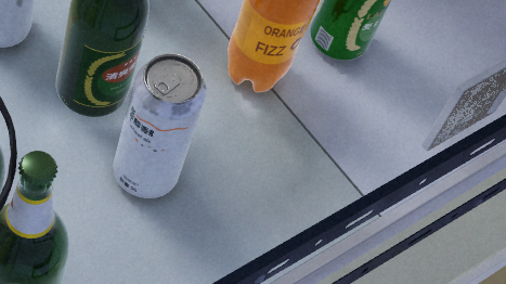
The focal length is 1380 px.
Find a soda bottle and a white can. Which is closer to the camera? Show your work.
Soda bottle: pixel (258, 29), depth ≈ 135.1 cm
White can: pixel (173, 105), depth ≈ 122.8 cm
Compare the depths: 122.8 < 135.1
Closer to the camera: white can
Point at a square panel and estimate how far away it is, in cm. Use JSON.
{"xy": [496, 82], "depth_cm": 112.5}
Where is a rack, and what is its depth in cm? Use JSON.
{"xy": [480, 167], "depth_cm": 144.0}
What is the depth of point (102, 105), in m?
1.381
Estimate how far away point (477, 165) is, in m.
1.440
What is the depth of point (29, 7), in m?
1.388
